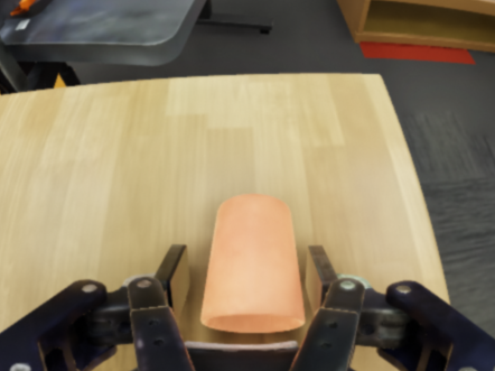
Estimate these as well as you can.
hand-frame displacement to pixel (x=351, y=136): Right by 2.4 inches; up by 2.1 inches; forward by 2.1 inches
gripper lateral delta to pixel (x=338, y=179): Right by 1.9 inches
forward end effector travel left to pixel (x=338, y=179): 1.3 inches
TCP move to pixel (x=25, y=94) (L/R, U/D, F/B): Left by 6.8 inches; up by 3.4 inches; forward by 3.2 inches
